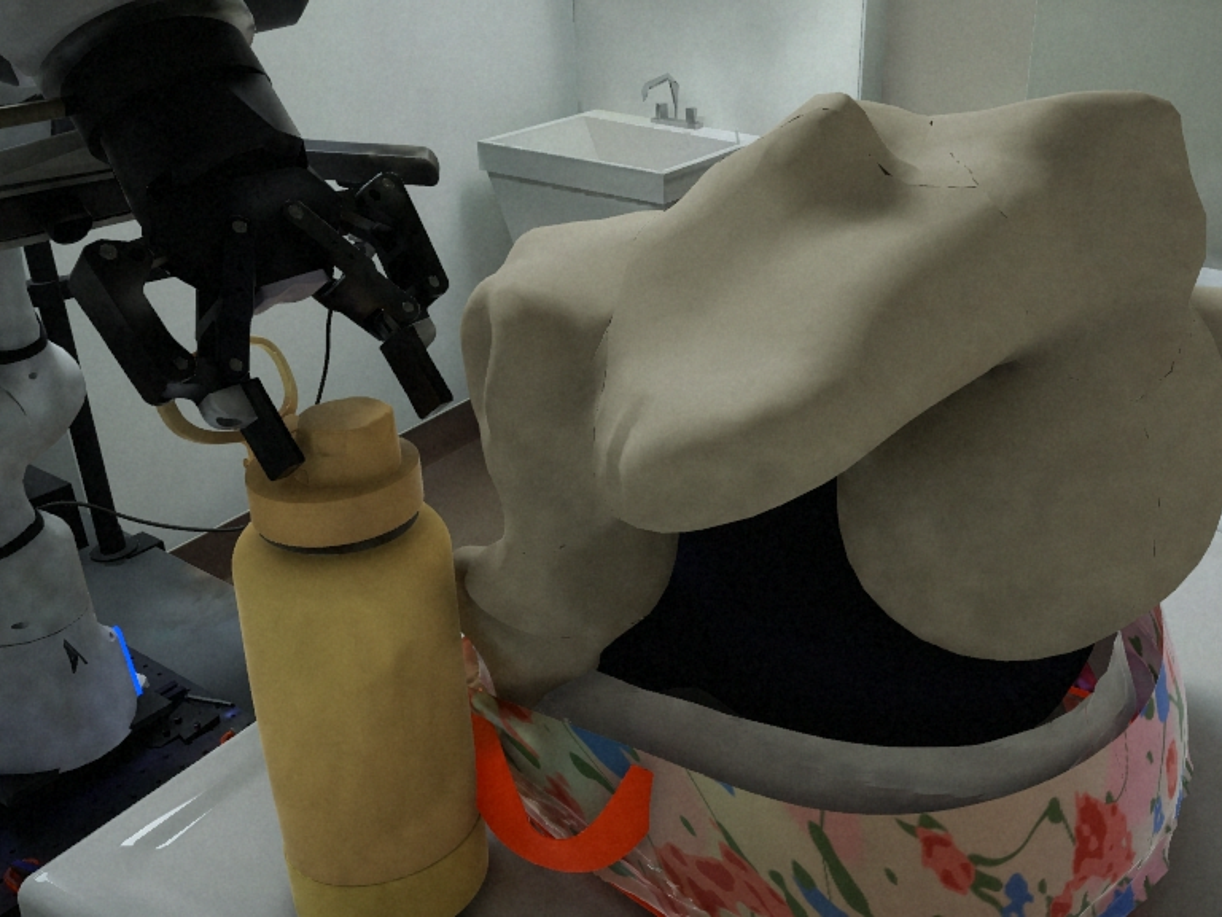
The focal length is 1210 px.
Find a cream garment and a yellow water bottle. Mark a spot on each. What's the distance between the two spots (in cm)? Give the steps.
Cream garment: at (772, 322), depth: about 38.9 cm
Yellow water bottle: at (385, 750), depth: about 51.9 cm
Difference in the image plane: about 23.6 cm
Depth difference = 51.9 - 38.9 = 13.0 cm
Total distance = sqrt(difference in the image plane^2 + depth difference^2) = sqrt(23.6^2 + 13.0^2) = 26.9 cm
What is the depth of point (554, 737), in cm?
56.1
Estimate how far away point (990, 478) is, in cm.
43.8
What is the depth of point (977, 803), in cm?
50.5
